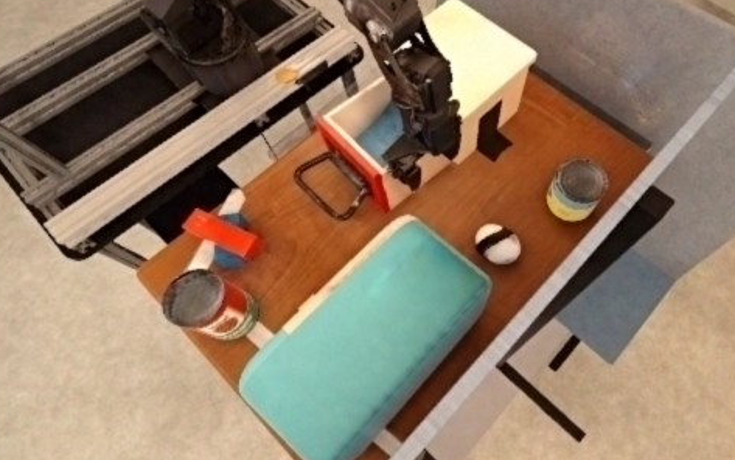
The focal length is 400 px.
[INFO] pixel (538, 269)/pixel (224, 403) farther from lens: pixel (224, 403)
[INFO] pixel (112, 111)/the red block at (240, 243) farther from lens: pixel (112, 111)
[INFO] the drawer at (337, 120)/pixel (457, 283) farther from lens: drawer at (337, 120)
[INFO] pixel (129, 271)/pixel (728, 34) farther from lens: pixel (129, 271)
[INFO] depth at pixel (644, 132) (inches): 21
[INFO] Distance (the red block at (240, 243), the drawer at (337, 120)) (inches): 7
